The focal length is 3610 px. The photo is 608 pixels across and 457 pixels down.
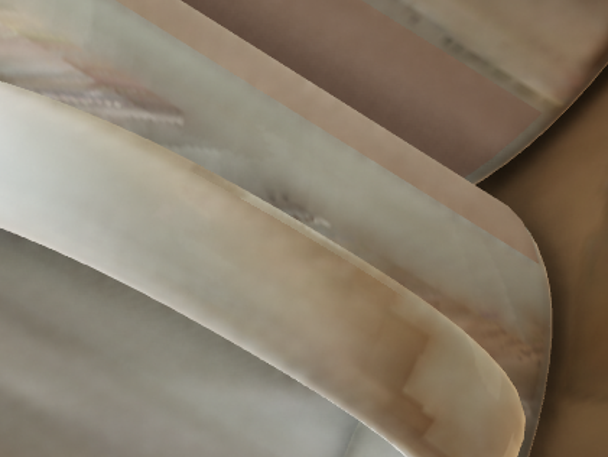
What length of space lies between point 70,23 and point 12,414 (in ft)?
0.136

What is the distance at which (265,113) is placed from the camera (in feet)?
1.261

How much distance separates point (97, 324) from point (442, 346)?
0.040m

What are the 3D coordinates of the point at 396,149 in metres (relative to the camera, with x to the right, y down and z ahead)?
(0.010, -0.009, 0.400)

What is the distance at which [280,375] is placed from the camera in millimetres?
371

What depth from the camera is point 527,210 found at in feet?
1.374

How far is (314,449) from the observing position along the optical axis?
0.372 meters

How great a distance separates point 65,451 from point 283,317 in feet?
0.136

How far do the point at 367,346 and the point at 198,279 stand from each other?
0.70 inches

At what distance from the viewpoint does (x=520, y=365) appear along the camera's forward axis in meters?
0.388

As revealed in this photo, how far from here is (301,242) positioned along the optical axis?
1.090 ft

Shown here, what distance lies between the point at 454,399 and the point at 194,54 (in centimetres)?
6.0

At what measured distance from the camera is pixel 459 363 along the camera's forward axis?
1.119 feet

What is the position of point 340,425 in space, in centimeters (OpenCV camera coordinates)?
(0.4, 2.0, 37.3)

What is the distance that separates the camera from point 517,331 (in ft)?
1.280

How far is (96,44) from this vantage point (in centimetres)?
37.2

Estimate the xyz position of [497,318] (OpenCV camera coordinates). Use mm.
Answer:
(21, 10, 389)
